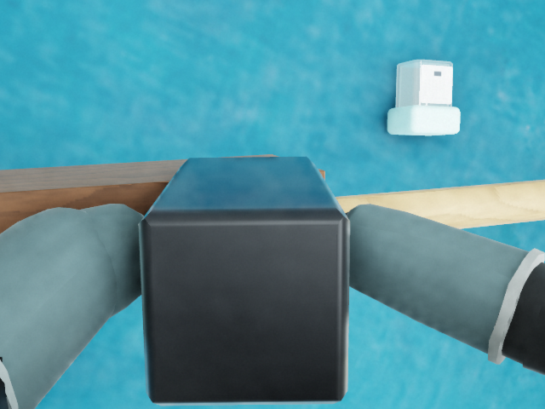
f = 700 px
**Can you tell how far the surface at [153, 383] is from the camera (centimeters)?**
9.5 cm

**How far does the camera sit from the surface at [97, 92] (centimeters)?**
26.6 cm

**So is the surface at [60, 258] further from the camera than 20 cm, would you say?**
no

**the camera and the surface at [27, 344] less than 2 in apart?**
no

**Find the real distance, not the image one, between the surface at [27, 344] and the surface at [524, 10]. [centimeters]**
31.2 cm

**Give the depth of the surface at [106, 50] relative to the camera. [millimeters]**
265 mm

